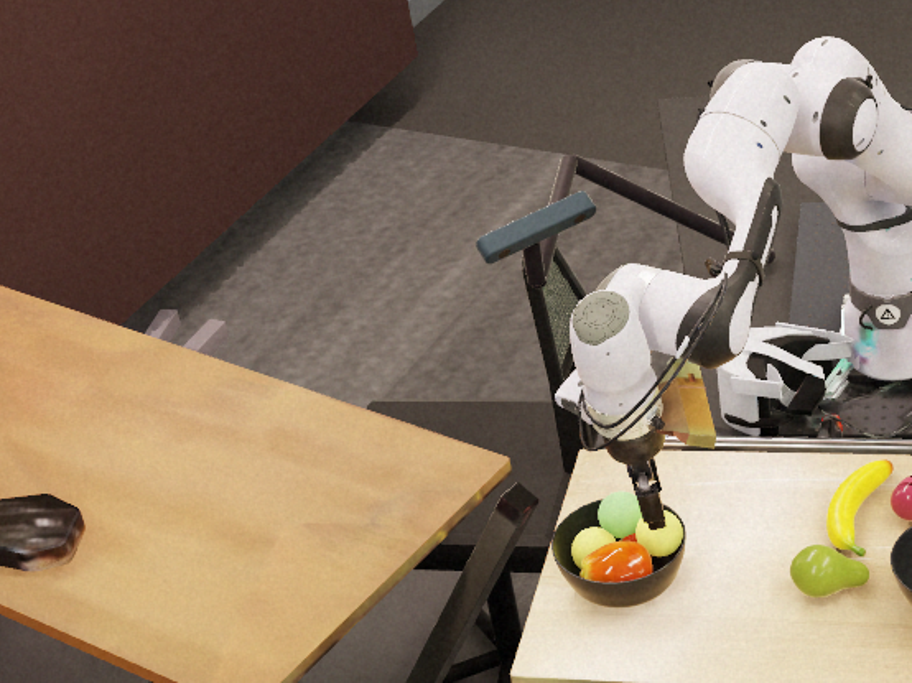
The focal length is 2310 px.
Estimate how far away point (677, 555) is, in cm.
287.1
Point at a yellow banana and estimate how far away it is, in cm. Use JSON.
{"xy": [846, 494], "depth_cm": 295.3}
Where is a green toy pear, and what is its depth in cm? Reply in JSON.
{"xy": [809, 578], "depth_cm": 282.4}
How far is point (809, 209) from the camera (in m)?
3.807
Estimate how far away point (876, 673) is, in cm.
273.2
